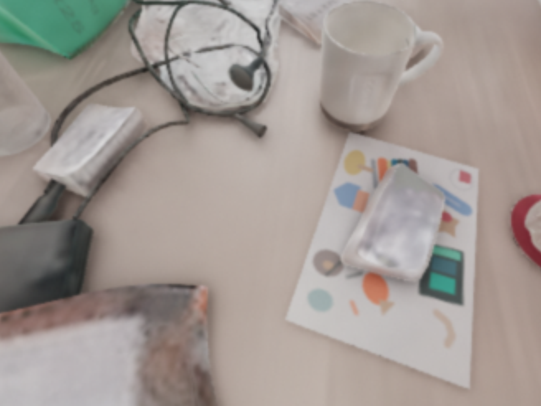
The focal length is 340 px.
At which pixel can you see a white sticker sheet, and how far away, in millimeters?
(404, 319), 283 millimeters

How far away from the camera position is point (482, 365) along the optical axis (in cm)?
26.6

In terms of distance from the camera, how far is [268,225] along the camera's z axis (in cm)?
32.9

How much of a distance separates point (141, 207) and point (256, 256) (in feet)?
0.406

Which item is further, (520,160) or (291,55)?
(291,55)

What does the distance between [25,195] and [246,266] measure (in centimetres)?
22.8

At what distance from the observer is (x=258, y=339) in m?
0.286

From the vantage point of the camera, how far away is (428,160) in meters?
0.351

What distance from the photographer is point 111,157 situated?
35.5 cm

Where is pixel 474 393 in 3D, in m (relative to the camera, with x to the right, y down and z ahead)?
(0.160, 0.143, 0.259)

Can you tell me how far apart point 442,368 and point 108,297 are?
0.859ft

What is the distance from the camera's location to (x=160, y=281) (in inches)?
12.27

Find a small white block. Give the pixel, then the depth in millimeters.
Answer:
(124, 126), 357 millimeters

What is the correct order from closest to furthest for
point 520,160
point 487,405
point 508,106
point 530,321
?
1. point 487,405
2. point 530,321
3. point 520,160
4. point 508,106

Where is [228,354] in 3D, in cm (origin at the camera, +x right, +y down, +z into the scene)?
(-2.8, 11.4, 28.3)

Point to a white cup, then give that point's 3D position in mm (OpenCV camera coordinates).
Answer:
[375, 33], at (117, -186, 339)

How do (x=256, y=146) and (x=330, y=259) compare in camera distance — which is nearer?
(x=330, y=259)

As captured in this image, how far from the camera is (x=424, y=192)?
0.315 meters

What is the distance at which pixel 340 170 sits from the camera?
0.350 meters

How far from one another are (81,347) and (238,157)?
20.6 centimetres
